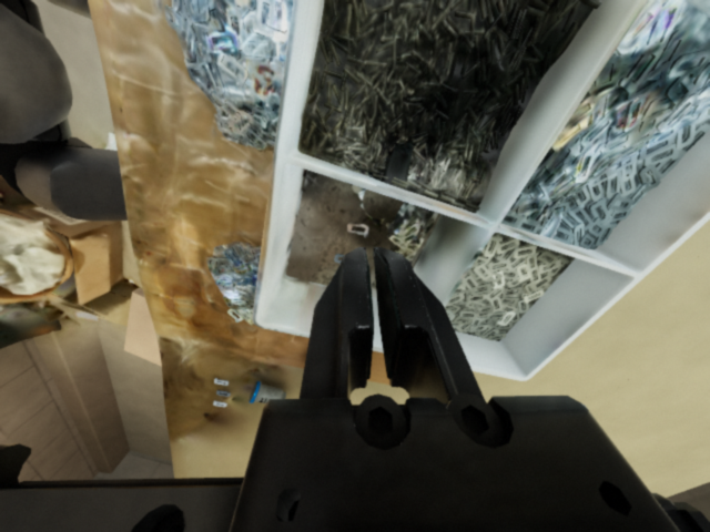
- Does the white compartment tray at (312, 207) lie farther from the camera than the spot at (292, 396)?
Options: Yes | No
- No
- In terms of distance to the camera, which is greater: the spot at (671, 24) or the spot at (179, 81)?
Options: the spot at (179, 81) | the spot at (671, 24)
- the spot at (179, 81)
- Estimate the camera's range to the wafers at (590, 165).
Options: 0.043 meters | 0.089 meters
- 0.089 meters
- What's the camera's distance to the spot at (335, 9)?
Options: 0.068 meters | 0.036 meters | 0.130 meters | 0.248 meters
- 0.068 meters
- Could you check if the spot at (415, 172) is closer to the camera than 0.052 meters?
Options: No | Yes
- No
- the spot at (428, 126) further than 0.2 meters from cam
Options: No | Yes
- No
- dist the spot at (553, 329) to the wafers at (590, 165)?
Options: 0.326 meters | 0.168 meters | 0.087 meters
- 0.087 meters
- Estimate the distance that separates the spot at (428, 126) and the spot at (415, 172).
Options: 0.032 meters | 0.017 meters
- 0.017 meters
